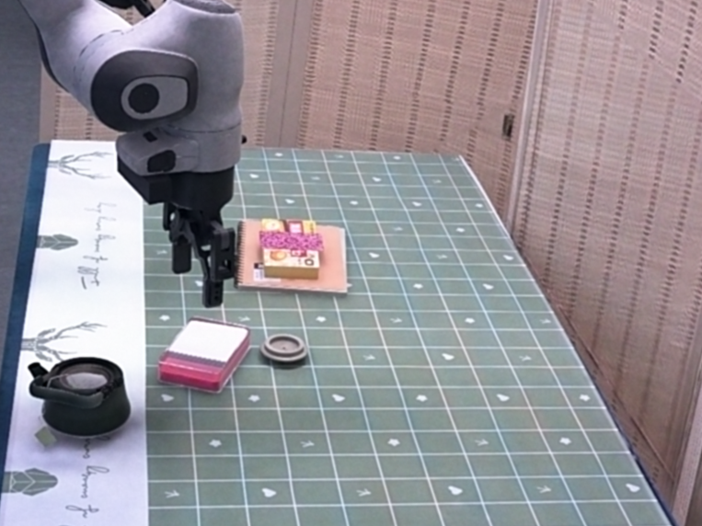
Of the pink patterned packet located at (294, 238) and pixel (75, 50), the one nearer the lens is pixel (75, 50).
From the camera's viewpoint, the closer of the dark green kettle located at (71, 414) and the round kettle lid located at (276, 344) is the dark green kettle.
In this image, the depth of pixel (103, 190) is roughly 2.16 m.
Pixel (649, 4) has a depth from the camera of 1.86 m.
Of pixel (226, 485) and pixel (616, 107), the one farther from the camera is pixel (616, 107).
